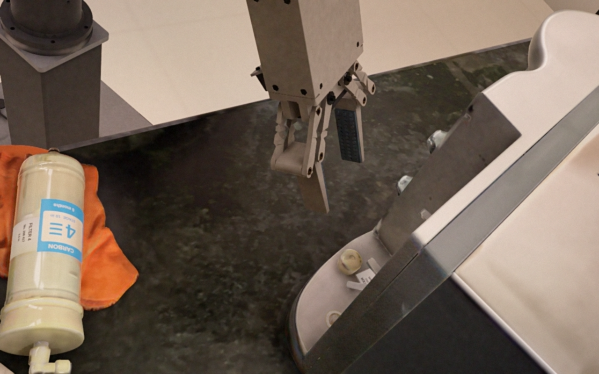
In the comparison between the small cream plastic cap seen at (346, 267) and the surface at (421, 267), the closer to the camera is the surface at (421, 267).
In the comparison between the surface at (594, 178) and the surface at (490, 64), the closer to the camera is the surface at (594, 178).
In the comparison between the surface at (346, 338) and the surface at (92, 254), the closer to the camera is the surface at (346, 338).
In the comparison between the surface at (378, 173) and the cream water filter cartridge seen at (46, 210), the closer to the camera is the cream water filter cartridge seen at (46, 210).
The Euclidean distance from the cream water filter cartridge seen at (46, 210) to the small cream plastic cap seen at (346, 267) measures 0.270 metres.
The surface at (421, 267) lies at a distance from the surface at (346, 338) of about 0.127 metres.
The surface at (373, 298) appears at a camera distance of 0.405 metres.
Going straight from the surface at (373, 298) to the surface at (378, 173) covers 0.325 metres.
